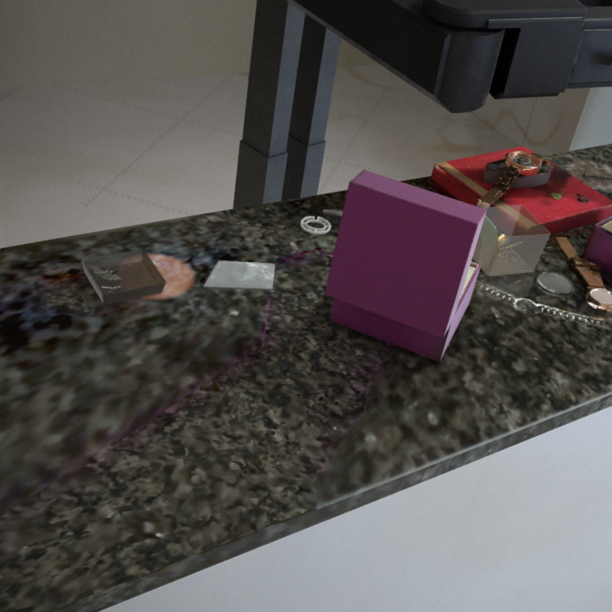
> Guess how far the round grey disc near x=553, y=285 is from the lens.
928mm
> How far is the transparent dark case near x=126, y=268 from the round grey disc near x=553, y=285?
445mm
> please estimate depth for the purple watch box near x=377, y=276
738mm
> what is distance of the transparent dark case near x=126, y=268 to the camera
844mm
> Can you tell how far the rose gold link watch near x=517, y=162 is from the camera?
1048mm
> I want to know how far the spot at pixel x=280, y=107 is from the camera.
1443mm
> Work out how far the spot at pixel x=569, y=277 is from the camera's viewpoint.
948mm
